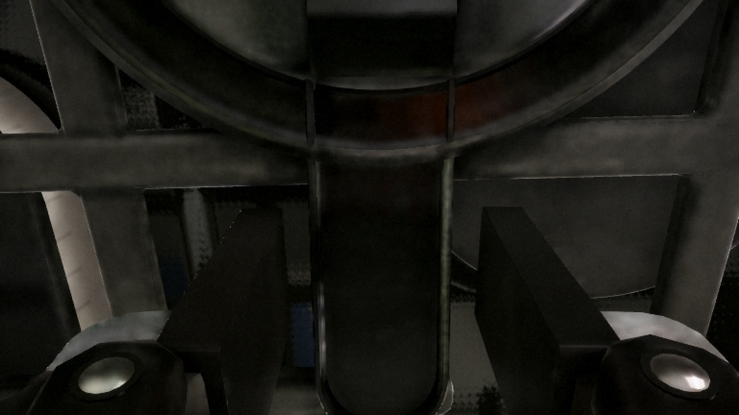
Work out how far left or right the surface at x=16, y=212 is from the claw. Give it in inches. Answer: Roughly 3.4 inches left for the surface at x=16, y=212.
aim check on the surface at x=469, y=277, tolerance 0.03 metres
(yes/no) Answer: No
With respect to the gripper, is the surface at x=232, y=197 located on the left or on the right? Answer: Going by the photo, left.
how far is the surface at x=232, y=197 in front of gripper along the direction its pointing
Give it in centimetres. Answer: Close to 6.2 centimetres.
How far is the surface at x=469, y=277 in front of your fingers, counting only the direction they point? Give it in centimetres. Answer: 5.9 centimetres or so.
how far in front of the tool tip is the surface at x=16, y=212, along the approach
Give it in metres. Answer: 0.032 metres or so.
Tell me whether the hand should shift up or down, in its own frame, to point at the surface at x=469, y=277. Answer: You'd move down.
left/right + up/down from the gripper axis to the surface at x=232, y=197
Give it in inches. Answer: Move the gripper 1.7 inches left and 0.5 inches down.
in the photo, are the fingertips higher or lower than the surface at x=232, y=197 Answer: In the photo, the fingertips appear lower than the surface at x=232, y=197.
